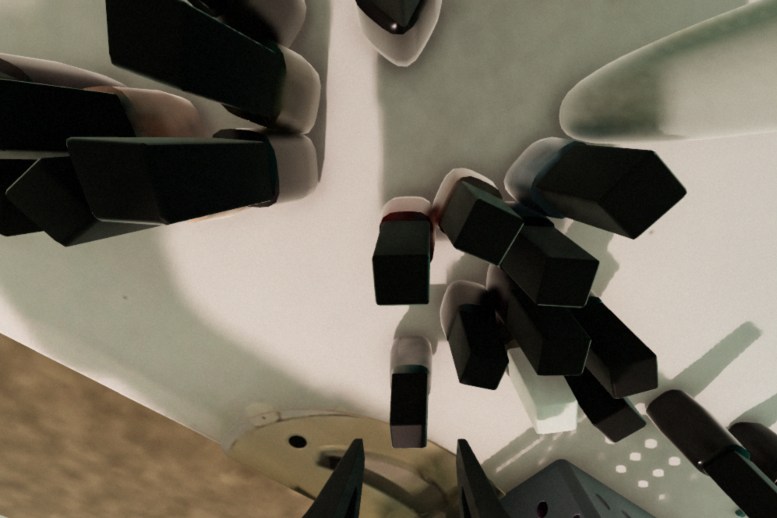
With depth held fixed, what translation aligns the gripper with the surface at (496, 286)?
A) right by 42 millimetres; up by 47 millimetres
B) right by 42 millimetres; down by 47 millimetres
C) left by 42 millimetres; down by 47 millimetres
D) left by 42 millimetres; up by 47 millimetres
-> A)
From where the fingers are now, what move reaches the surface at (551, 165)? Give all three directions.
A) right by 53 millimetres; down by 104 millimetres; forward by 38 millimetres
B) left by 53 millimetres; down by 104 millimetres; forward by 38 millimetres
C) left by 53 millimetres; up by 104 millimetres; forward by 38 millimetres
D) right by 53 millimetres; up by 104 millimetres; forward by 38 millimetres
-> D)
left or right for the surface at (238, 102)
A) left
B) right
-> A)
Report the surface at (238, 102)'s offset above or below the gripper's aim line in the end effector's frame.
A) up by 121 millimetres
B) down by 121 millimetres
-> A)
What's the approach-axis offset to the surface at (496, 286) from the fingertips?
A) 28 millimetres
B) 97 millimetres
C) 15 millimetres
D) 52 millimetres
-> D)
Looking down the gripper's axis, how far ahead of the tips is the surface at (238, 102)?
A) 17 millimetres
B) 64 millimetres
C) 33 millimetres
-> A)
